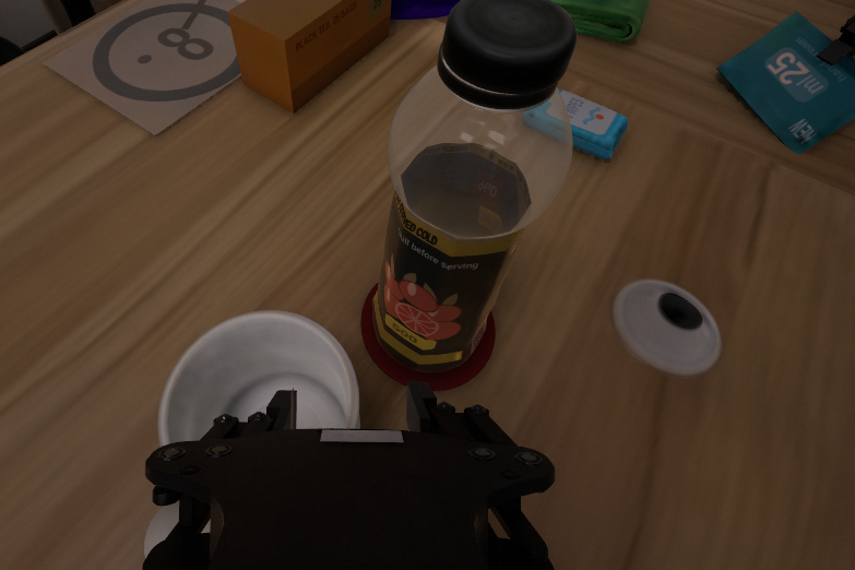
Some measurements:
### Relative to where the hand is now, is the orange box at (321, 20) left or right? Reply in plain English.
To reach the orange box at (321, 20), the hand has to go left.

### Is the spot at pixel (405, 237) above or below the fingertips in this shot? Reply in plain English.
In the shot, the spot at pixel (405, 237) is above the fingertips.

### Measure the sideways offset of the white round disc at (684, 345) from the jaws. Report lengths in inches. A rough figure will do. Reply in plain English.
Compared with the fingertips, the white round disc at (684, 345) sits off to the side by 9 in to the right.

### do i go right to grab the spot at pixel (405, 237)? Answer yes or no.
yes

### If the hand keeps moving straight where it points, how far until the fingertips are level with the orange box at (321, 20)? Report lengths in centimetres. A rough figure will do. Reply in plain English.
In the gripper's forward direction, the gap from the tips to the orange box at (321, 20) measures 24 cm.

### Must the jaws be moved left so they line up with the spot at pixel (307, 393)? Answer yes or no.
yes

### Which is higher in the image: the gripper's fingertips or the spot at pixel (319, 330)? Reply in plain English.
In the image, the spot at pixel (319, 330) appears higher than the gripper's fingertips.

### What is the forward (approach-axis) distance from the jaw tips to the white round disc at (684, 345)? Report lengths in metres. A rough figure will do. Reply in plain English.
The remaining forward travel before the fingers are even with the white round disc at (684, 345) is 0.16 m.

